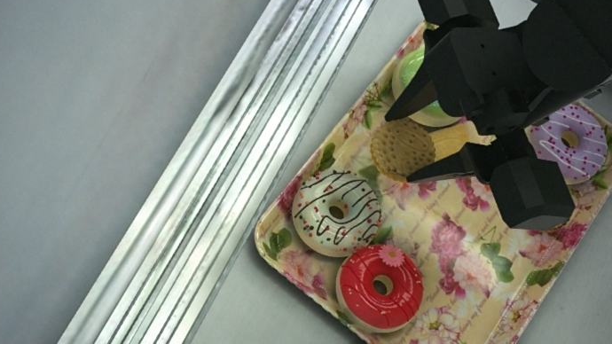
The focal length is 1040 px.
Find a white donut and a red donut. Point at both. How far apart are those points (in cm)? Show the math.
White donut: pixel (328, 189), depth ≈ 80.3 cm
Red donut: pixel (388, 312), depth ≈ 77.3 cm
Gap in the image plane ≈ 10.0 cm
Depth gap = 80.3 - 77.3 = 3.0 cm
Straight-line distance = sqrt(gap in the image plane^2 + depth gap^2) = sqrt(10.0^2 + 3.0^2) = 10.4 cm
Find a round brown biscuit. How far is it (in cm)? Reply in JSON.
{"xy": [399, 160], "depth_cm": 75.6}
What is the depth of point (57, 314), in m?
0.700
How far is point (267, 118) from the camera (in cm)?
89.0
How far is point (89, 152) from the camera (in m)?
0.484
